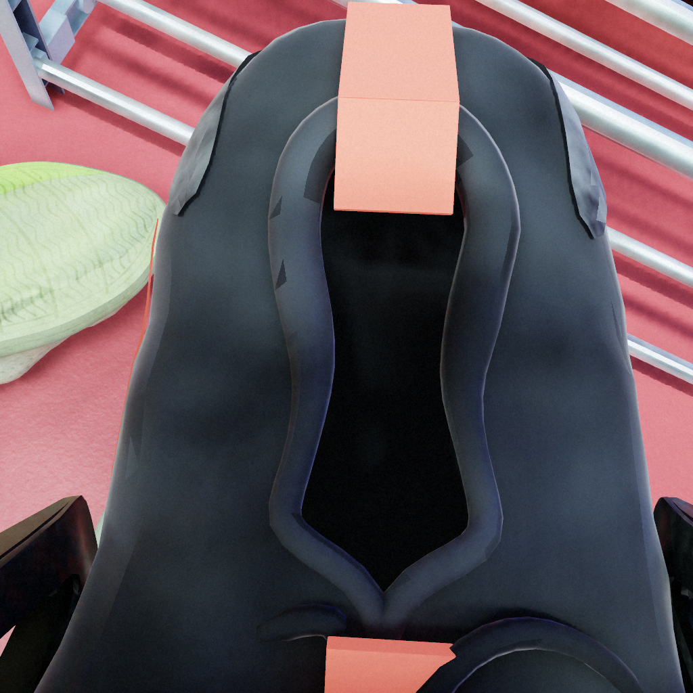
- the grey metal shoe rack at (43,54) left/right of gripper: Left
- hand-cam up/down offset from the gripper axis to the grey metal shoe rack at (43,54): Up by 5.7 cm
